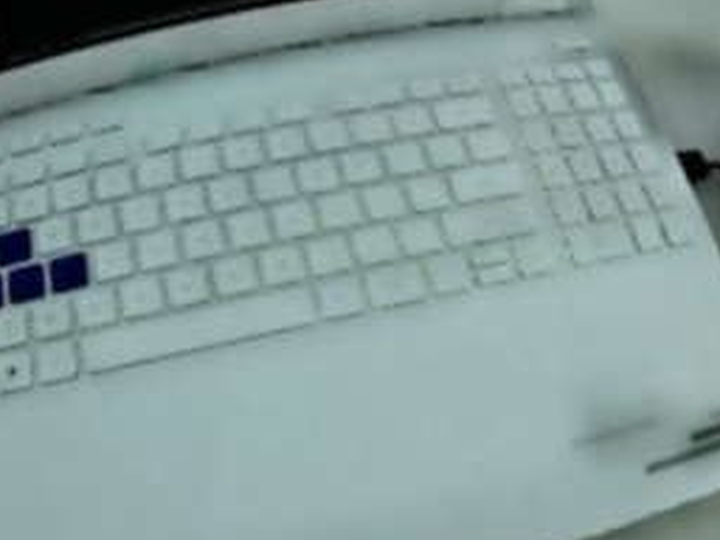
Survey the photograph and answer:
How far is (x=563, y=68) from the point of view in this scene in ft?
1.058

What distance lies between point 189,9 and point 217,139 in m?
0.060

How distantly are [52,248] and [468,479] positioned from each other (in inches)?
7.27

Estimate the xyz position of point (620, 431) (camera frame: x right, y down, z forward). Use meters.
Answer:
(0.101, 0.059, 0.255)

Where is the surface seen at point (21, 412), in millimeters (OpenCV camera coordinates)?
(-127, 52, 241)

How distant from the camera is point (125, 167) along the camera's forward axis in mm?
285

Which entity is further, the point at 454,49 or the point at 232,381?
the point at 454,49

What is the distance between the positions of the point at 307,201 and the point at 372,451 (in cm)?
10.3

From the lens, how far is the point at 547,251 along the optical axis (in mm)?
282

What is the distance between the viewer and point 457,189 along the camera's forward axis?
29.0 cm

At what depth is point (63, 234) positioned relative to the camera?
0.270 metres

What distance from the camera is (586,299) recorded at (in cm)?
27.6

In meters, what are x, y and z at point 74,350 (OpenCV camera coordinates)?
(-0.108, 0.029, 0.253)

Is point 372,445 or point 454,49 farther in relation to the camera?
point 454,49

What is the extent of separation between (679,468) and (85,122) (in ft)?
0.940

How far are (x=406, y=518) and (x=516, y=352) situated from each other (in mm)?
75

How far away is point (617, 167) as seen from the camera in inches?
11.88

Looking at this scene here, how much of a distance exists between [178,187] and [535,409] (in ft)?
0.545

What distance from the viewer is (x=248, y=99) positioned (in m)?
0.303

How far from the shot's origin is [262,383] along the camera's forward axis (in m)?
0.253
